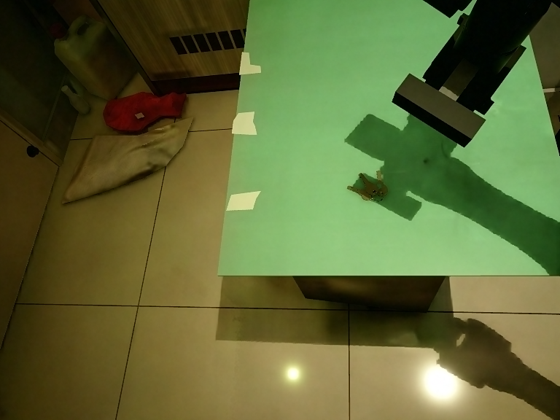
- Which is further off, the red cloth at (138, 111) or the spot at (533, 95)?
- the red cloth at (138, 111)
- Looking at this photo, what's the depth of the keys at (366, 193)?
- 64.1 centimetres
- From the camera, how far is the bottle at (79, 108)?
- 157.6 centimetres
